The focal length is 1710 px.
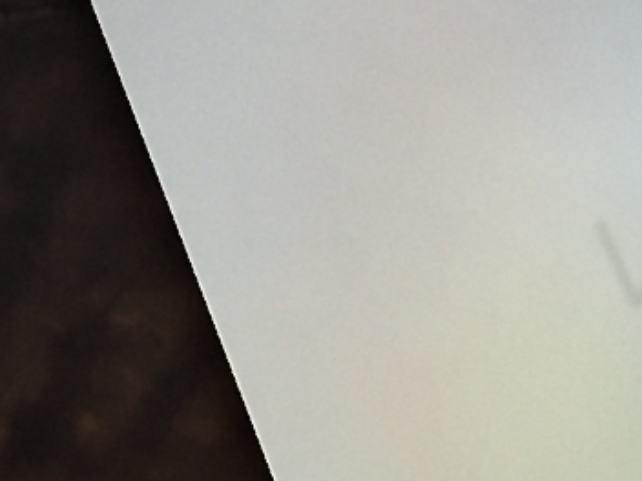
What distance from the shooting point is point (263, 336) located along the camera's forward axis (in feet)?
0.565

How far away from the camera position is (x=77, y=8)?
0.631 feet

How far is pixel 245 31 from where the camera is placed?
181mm

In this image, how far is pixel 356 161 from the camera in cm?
17.6

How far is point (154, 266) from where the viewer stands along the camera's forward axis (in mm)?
184

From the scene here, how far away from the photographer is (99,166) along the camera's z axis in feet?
0.615

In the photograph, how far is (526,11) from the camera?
17.9 cm

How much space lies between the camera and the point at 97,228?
7.31 inches

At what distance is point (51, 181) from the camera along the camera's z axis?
0.187m
